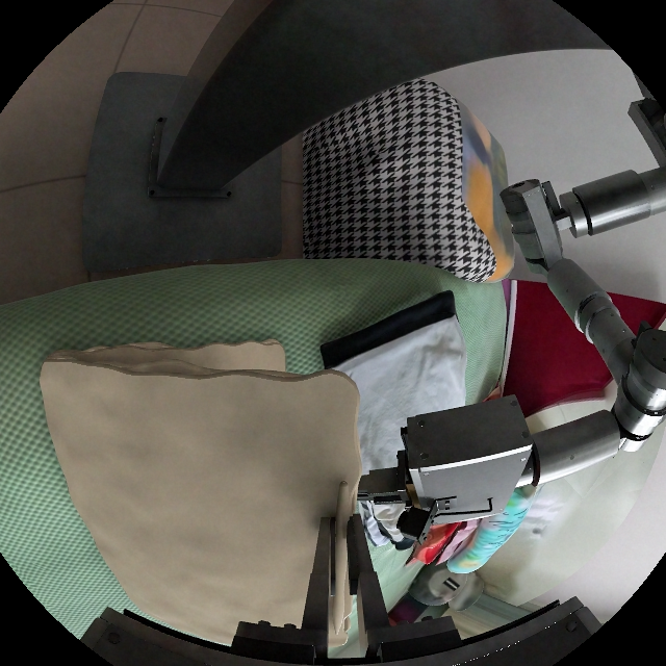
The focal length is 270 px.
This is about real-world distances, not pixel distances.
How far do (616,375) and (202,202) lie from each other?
73.9cm

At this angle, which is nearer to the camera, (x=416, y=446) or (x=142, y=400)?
(x=142, y=400)

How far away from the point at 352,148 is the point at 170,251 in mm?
485

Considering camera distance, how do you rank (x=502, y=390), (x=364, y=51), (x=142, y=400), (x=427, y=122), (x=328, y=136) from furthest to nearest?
(x=502, y=390) > (x=328, y=136) > (x=427, y=122) > (x=364, y=51) > (x=142, y=400)

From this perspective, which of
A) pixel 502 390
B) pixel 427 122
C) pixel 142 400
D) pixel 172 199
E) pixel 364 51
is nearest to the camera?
pixel 142 400

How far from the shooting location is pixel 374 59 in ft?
0.494

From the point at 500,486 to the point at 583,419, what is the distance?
9.9 centimetres

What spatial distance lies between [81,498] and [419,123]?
0.721 metres

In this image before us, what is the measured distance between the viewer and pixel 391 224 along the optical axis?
0.553 metres

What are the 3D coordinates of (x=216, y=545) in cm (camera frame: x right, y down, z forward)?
(-6.8, 12.5, 11.7)

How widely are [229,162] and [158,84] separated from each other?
1.184 ft

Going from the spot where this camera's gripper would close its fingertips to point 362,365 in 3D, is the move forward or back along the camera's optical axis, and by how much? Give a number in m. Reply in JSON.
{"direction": "forward", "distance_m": 0.175}

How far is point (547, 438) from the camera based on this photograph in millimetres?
166

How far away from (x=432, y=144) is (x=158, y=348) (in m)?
0.570

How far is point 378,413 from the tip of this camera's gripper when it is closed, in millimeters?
199

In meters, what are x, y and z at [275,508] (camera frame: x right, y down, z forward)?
(-0.029, 0.088, 0.116)

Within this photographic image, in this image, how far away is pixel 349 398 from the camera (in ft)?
0.370

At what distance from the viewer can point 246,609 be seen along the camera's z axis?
124 millimetres

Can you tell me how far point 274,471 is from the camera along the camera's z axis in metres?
0.115

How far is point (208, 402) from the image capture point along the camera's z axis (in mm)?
111

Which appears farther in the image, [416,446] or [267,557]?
[416,446]

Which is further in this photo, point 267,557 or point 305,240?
point 305,240

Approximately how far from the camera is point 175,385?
0.109m

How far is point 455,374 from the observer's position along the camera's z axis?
0.373 m

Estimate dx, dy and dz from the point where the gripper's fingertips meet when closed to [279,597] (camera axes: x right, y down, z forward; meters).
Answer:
(-0.041, 0.083, 0.005)

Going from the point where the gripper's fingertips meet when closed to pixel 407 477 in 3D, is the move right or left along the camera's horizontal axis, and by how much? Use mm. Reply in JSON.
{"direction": "right", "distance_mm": 56}

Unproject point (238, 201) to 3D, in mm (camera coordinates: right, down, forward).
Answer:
(-224, -313, 575)
